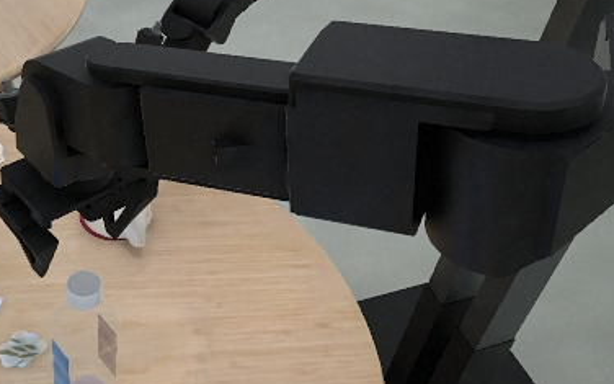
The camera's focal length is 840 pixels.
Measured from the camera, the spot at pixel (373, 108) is 0.459 m away.
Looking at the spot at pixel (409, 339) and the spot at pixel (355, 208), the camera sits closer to the spot at pixel (355, 208).
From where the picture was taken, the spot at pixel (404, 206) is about 0.487 m away.
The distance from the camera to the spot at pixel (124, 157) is 0.560 m.
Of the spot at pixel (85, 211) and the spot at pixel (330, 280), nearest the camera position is the spot at pixel (85, 211).
